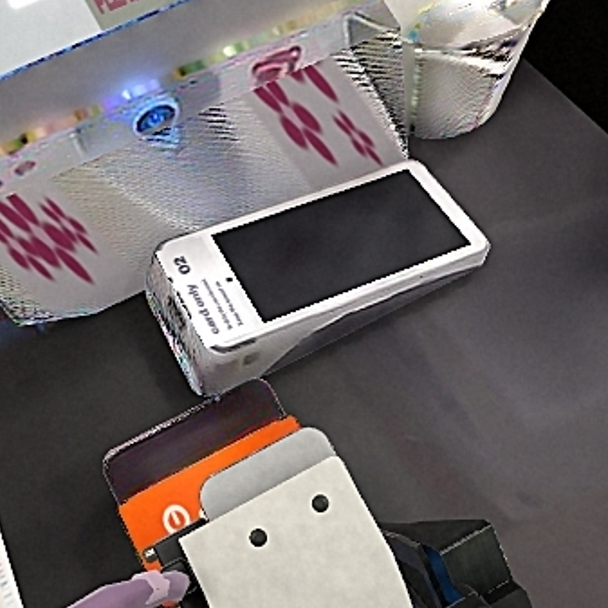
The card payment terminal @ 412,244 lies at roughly forty-two centimetres from the camera.
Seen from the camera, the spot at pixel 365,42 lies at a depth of thirty-five centimetres.
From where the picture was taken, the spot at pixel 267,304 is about thirty-nine centimetres away.
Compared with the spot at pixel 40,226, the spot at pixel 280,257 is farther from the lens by six centimetres.
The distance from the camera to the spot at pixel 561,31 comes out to sixty centimetres.
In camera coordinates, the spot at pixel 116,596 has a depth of sixteen centimetres.
